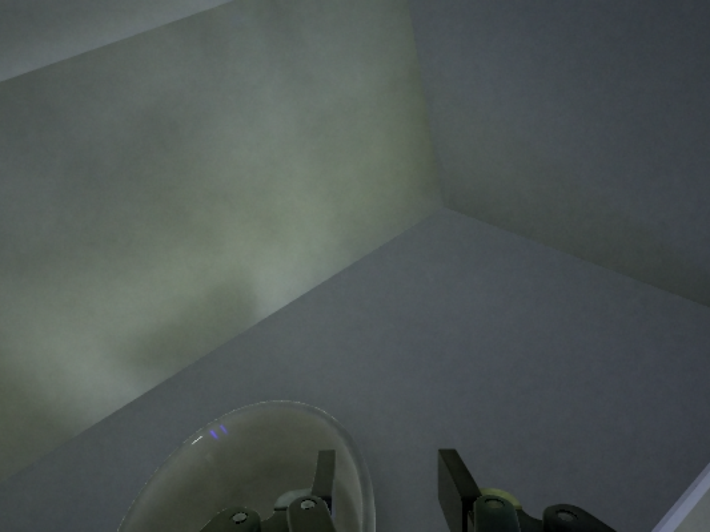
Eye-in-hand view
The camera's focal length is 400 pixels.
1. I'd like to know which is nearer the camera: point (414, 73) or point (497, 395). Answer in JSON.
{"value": "point (497, 395)"}
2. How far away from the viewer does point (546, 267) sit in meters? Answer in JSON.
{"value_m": 0.343}
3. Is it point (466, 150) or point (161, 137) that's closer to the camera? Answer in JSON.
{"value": "point (161, 137)"}
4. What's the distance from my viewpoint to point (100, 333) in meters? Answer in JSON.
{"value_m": 0.319}
